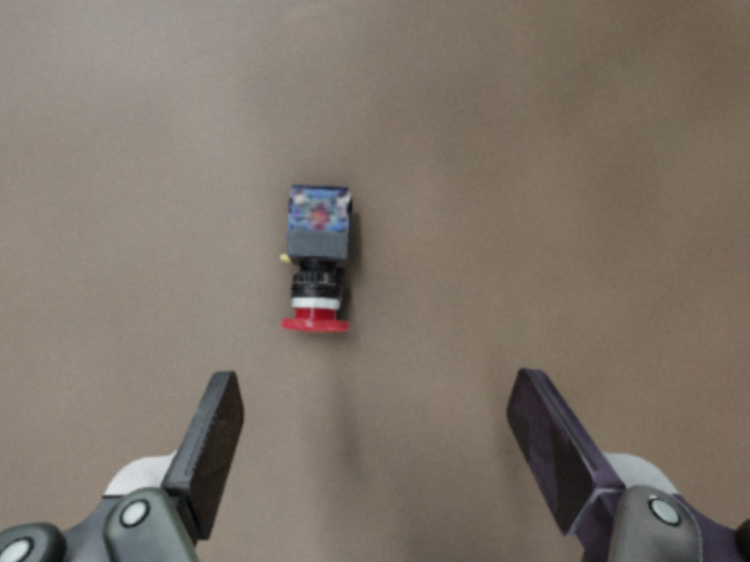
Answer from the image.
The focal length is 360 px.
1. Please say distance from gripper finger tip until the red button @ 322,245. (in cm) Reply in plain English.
8.5 cm from the fingertips.
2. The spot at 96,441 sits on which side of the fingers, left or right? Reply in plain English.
Hmm, left.
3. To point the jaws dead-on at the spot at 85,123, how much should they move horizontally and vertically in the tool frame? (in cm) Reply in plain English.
Go 16.7 cm left and 6.2 cm up.
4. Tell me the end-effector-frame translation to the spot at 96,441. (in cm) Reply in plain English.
Go 15.9 cm left, 10.2 cm down and 4.6 cm forward.
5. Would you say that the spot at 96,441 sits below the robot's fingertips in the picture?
Yes.
